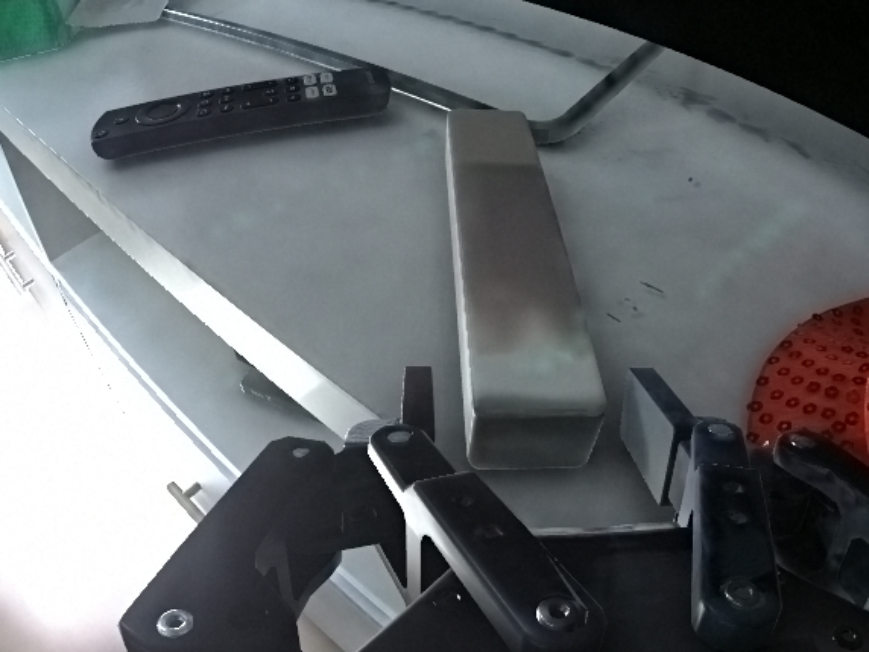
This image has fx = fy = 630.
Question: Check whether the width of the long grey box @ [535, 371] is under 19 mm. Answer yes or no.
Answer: no

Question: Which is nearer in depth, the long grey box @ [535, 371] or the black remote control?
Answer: the long grey box

